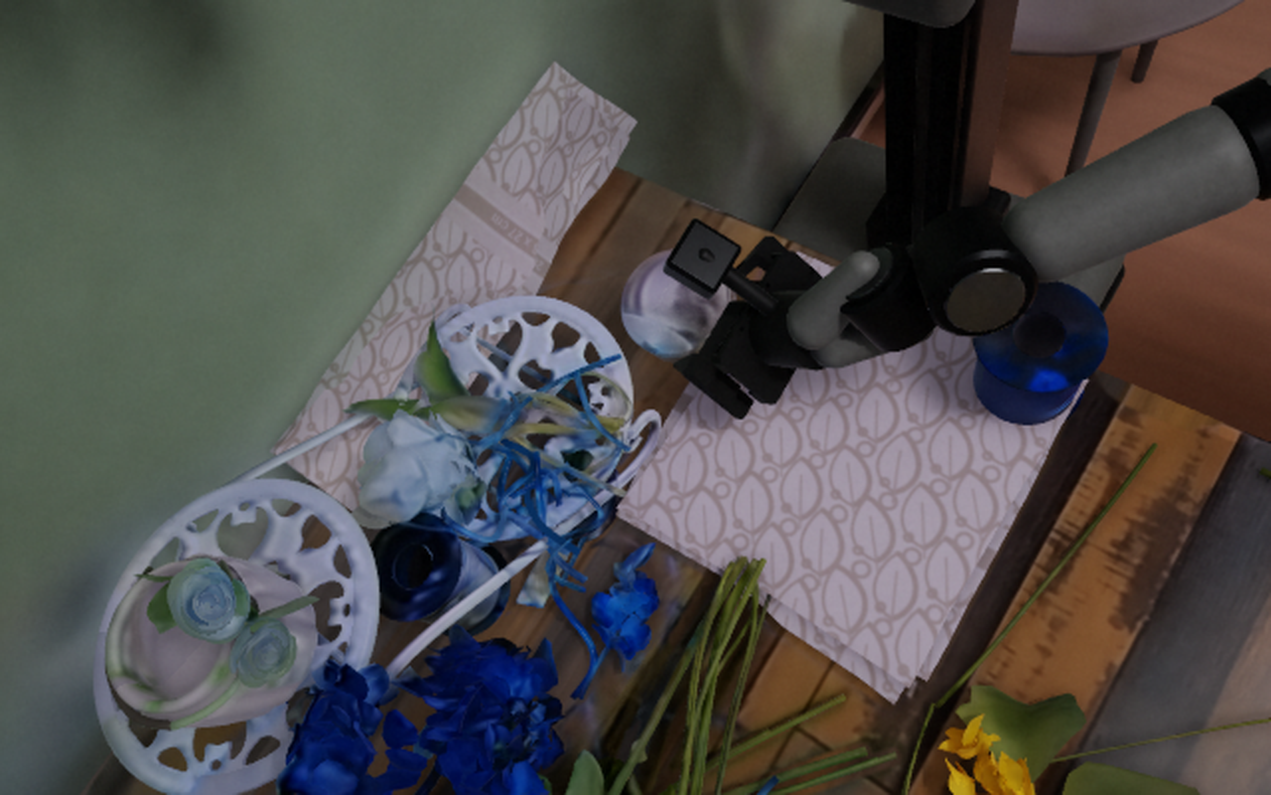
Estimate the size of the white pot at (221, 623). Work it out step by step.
Actual span: about 10.1 cm
Opposite edges: (207, 727), (215, 556)
Span in pixels = sqrt((215 - 207)^2 + (727 - 556)^2) = 171 px
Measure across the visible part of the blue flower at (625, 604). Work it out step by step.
Actual span: about 8.6 cm
Opposite edges: (625, 560), (625, 671)
Span in pixels = 671 - 560 = 111 px
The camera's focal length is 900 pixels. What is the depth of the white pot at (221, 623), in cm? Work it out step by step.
Depth = focal length * actual span / span in pixels = 900 * 10.1 / 171 = 53.2 cm
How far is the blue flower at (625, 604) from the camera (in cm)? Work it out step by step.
Depth = focal length * actual span / span in pixels = 900 * 8.6 / 111 = 69.7 cm
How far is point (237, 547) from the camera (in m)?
0.842
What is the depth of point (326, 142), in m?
0.720
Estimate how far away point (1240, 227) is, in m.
1.402
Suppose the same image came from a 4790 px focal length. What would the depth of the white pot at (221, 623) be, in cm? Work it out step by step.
Depth = focal length * actual span / span in pixels = 4790 * 10.1 / 171 = 282.9 cm
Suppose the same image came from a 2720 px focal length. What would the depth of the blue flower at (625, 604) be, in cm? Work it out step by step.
Depth = focal length * actual span / span in pixels = 2720 * 8.6 / 111 = 210.7 cm
